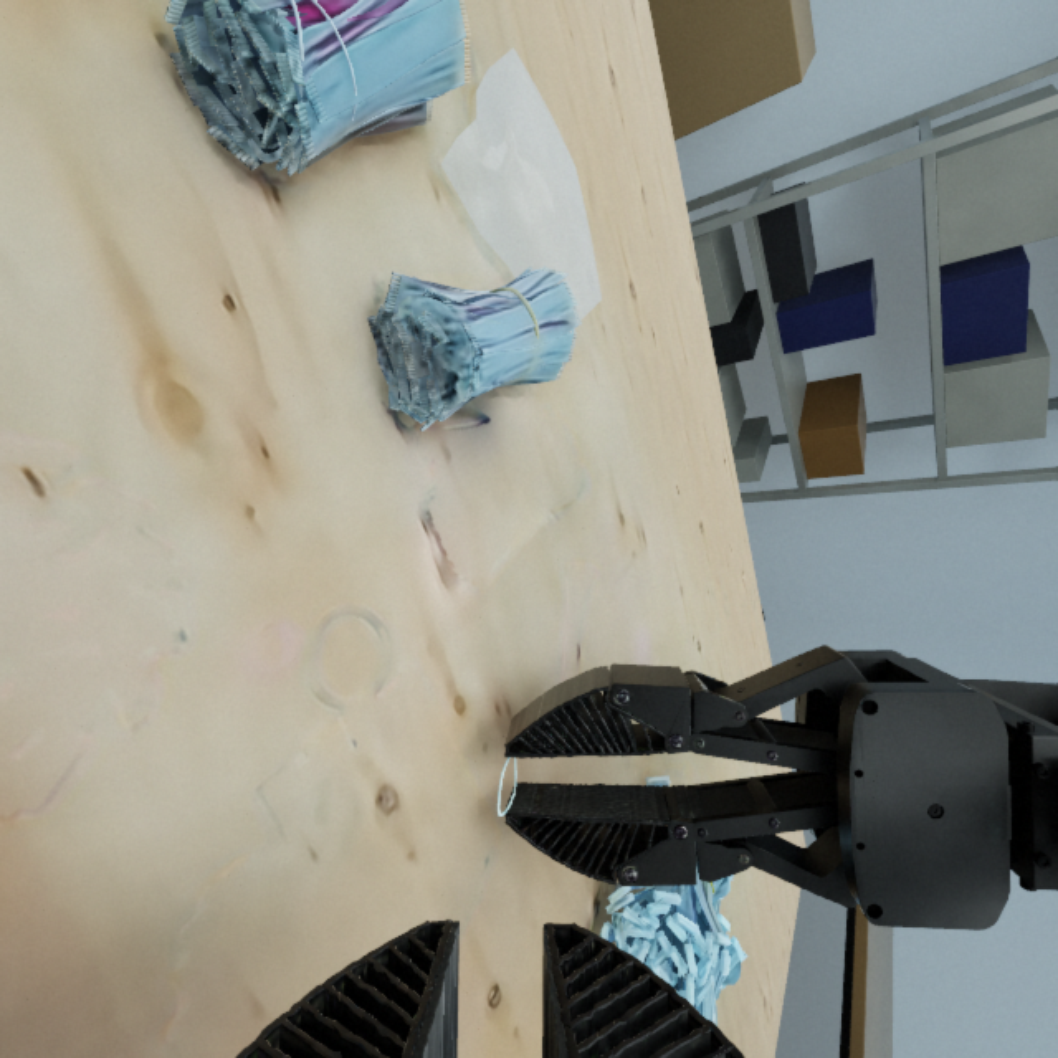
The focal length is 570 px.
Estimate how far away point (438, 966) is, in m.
0.090
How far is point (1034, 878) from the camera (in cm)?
18.2
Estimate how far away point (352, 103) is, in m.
0.159
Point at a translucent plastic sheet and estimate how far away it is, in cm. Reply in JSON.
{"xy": [506, 171], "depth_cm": 23.8}
